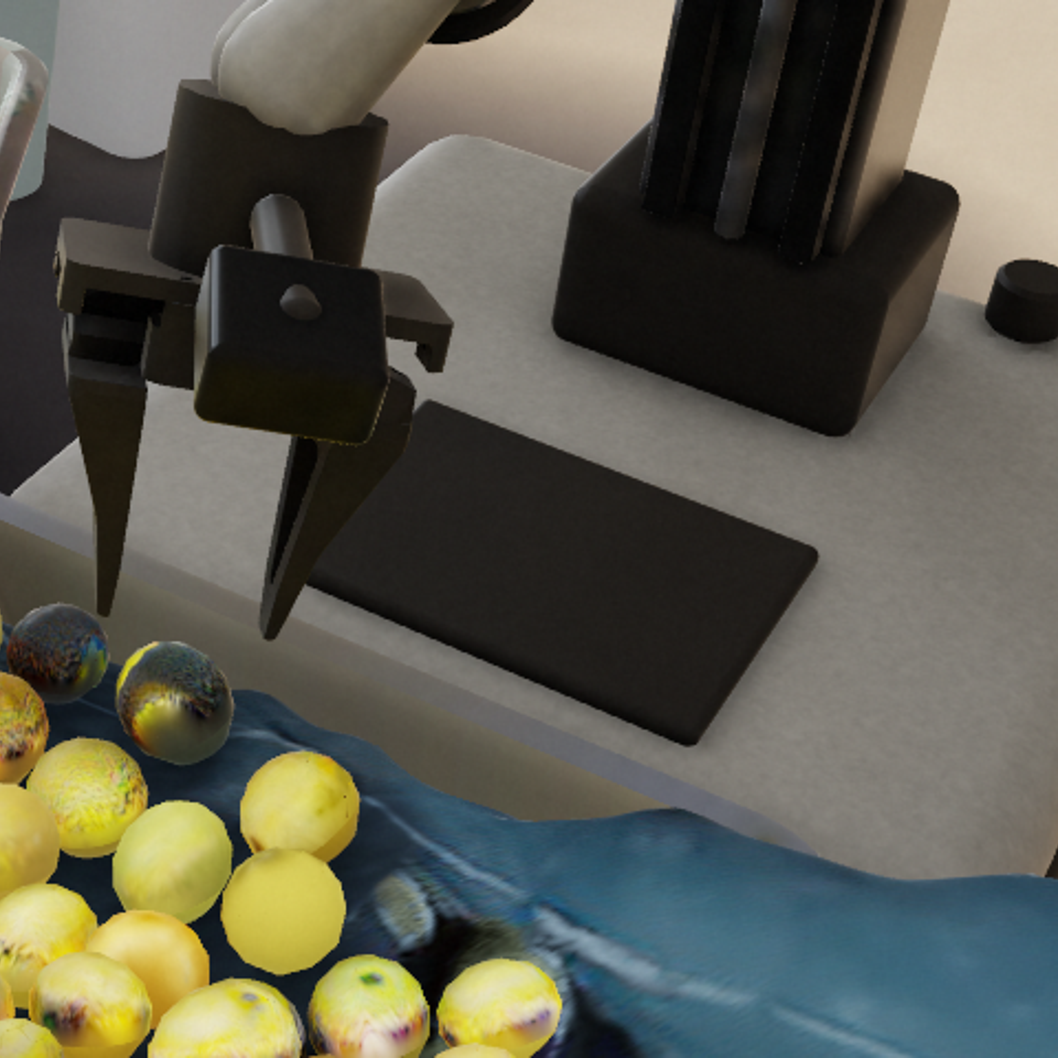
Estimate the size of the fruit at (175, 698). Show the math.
Real size: about 3.5 cm
Edge pixels: (175, 641), (175, 764)
Size in pixels = 764 - 641 = 123 px
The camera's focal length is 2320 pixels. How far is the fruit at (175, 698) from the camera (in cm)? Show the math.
Distance = focal length * real size / size in pixels = 2320 * 3.5 / 123 = 66.0 cm
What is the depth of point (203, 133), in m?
0.589
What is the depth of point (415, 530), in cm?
101.4
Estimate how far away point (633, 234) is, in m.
1.102
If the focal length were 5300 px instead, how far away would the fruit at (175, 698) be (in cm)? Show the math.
Distance = focal length * real size / size in pixels = 5300 * 3.5 / 123 = 150.8 cm
